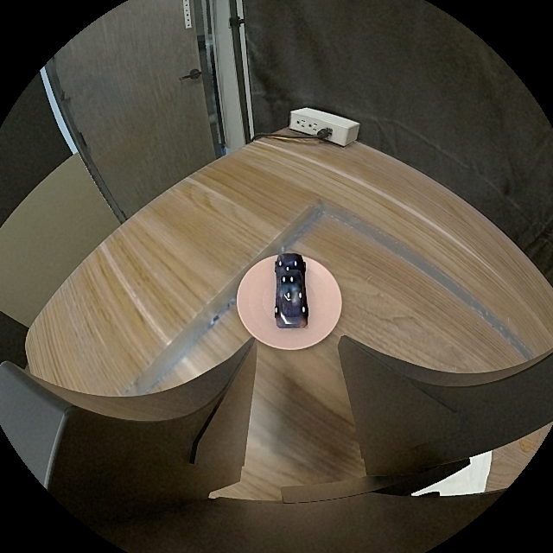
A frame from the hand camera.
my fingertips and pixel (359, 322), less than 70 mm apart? nope
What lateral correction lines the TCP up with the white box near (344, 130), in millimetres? 119 mm right
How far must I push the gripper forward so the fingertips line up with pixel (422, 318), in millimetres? 49 mm
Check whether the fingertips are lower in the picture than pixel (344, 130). yep
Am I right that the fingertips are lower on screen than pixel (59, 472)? nope
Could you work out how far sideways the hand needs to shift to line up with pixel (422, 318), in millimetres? 143 mm right
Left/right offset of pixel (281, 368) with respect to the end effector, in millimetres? 9 mm left
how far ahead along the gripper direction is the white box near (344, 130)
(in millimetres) 376 mm
